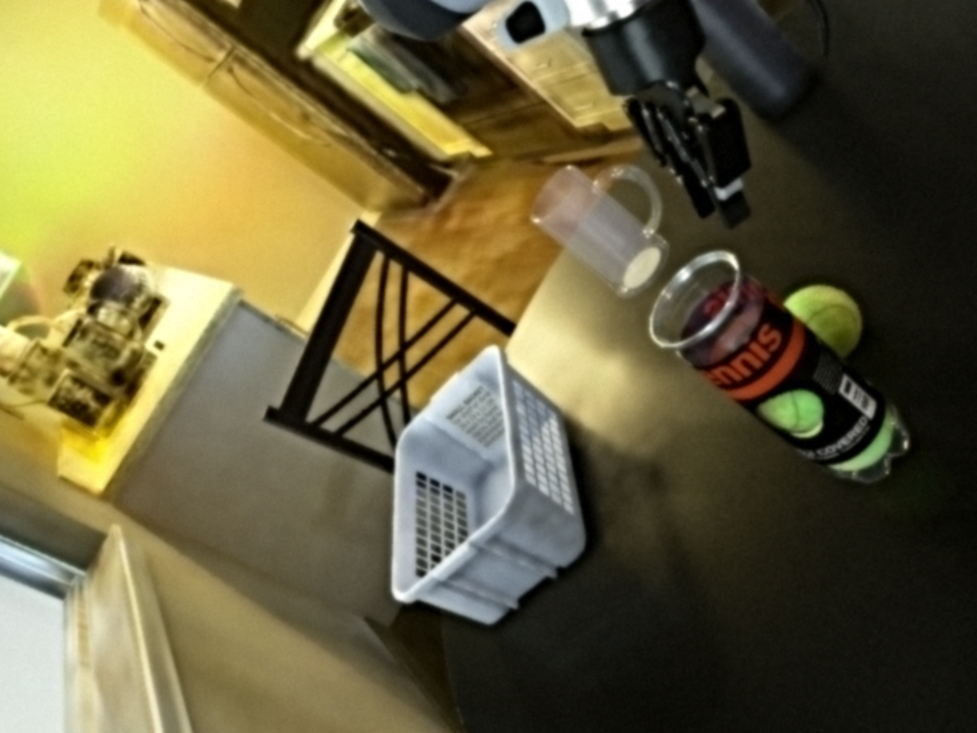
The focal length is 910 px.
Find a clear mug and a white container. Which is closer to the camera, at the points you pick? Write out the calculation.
Clear mug: pixel (580, 200), depth: about 102.9 cm
White container: pixel (457, 441), depth: about 114.7 cm
Comparison: 102.9 < 114.7
Closer to the camera: clear mug
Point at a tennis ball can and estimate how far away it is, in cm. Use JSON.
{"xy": [763, 377], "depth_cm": 61.4}
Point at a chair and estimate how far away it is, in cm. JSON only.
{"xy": [303, 392], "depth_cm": 163.3}
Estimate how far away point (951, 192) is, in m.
0.788
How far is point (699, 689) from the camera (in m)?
0.730
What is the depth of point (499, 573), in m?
0.941
